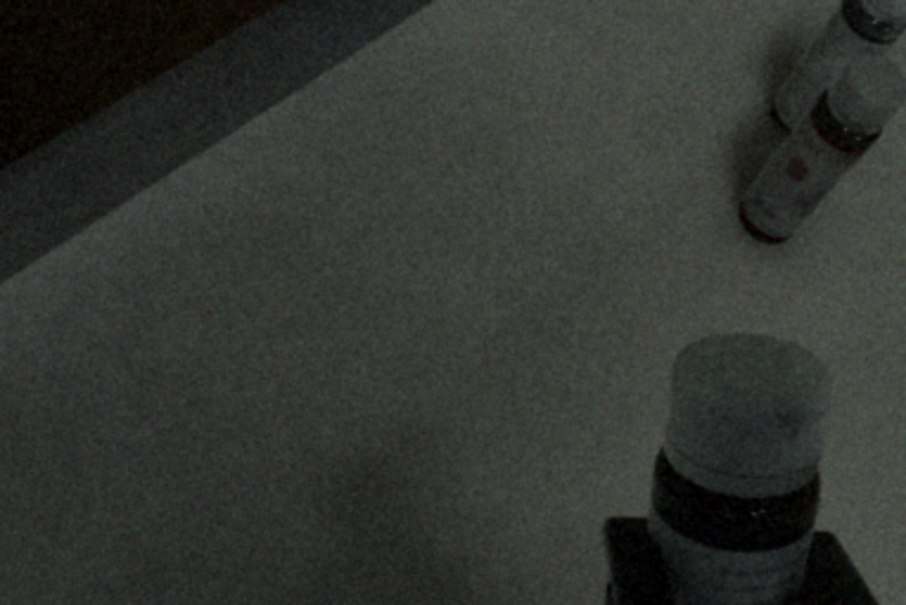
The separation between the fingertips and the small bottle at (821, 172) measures 233 millimetres.
